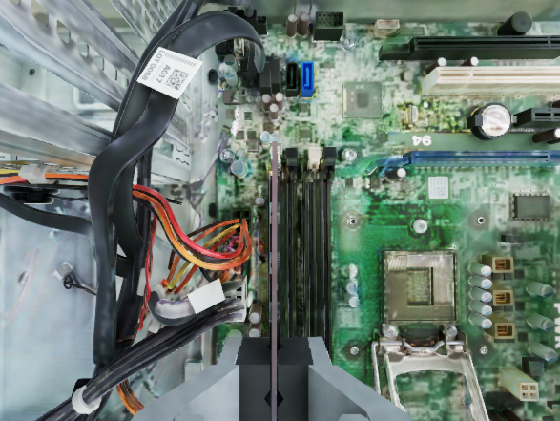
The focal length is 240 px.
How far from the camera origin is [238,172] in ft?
0.44

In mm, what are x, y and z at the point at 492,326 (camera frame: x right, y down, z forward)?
(119, 65, 136)

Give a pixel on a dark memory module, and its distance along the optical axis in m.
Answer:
(274, 298), 0.065 m

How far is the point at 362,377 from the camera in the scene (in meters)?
0.14

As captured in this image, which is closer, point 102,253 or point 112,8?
point 102,253

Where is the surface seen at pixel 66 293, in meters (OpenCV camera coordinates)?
(-0.137, 0.053, 0.157)

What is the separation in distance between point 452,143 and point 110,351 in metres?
0.20

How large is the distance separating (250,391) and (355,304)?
0.09 m

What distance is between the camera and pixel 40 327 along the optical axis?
0.16m

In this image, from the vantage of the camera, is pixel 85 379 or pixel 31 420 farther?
pixel 31 420

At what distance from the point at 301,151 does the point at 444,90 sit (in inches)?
3.41

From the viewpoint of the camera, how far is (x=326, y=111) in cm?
14.3

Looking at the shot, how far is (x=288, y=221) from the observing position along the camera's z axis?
0.14m

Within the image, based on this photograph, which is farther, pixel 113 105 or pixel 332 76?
pixel 332 76

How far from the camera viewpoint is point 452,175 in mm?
142

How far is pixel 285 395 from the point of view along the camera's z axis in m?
0.07

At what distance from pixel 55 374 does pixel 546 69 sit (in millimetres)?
339

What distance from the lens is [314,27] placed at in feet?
0.45
